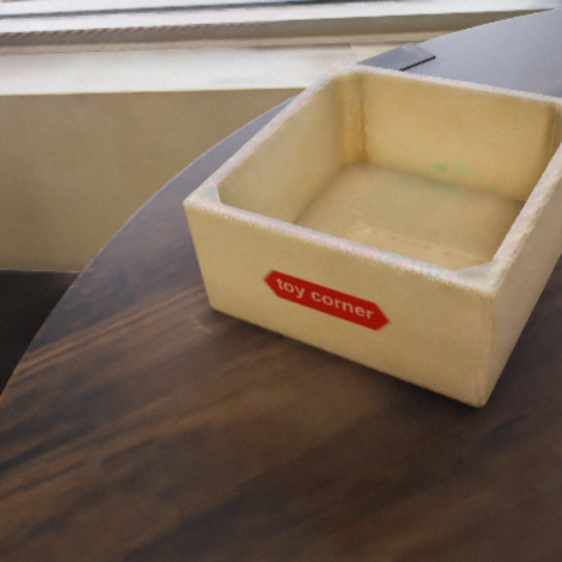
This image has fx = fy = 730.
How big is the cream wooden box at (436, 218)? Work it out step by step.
Physical span ~ 14.3 cm
Endpoints: (243, 146), (556, 263)
Span in pixels = sqrt((556 - 243)**2 + (263 - 146)**2) = 334 px
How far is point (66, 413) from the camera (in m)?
0.301
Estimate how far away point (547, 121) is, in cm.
32.6
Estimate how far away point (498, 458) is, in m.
0.264
